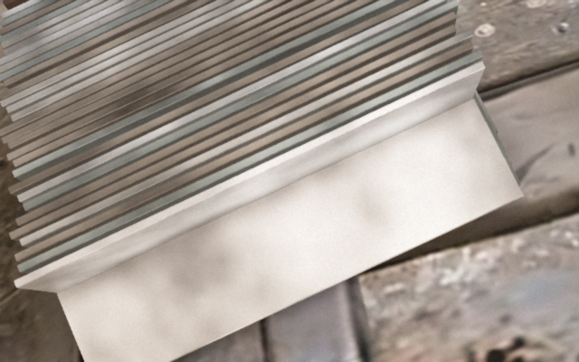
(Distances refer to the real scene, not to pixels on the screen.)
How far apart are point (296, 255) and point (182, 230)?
4.4cm

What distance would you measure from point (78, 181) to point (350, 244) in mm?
104

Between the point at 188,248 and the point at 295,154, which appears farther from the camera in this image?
the point at 188,248

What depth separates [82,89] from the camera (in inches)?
15.64

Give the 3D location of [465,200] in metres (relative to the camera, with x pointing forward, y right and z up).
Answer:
(0.363, 0.066, -0.007)

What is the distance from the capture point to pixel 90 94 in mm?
393

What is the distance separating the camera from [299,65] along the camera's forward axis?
0.359 m

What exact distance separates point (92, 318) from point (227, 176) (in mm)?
84

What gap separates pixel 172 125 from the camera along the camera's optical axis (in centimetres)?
36.0

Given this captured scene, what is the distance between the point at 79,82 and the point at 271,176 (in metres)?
0.110

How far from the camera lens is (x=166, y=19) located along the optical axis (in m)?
0.410

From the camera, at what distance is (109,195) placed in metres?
0.348

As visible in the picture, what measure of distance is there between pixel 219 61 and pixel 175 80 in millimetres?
19

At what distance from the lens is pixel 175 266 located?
1.210ft

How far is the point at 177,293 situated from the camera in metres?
0.367

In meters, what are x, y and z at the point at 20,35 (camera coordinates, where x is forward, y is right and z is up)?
(0.439, -0.122, 0.066)

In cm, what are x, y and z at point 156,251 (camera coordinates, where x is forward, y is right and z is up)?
(37.0, -5.1, -2.7)

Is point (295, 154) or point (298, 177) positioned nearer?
point (295, 154)

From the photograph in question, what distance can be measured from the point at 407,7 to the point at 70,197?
14.3 centimetres

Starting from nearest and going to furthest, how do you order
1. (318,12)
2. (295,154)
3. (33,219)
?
(295,154)
(33,219)
(318,12)

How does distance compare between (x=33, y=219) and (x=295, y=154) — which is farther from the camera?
(x=33, y=219)

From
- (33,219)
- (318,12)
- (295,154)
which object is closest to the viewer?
(295,154)

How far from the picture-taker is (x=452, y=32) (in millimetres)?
345
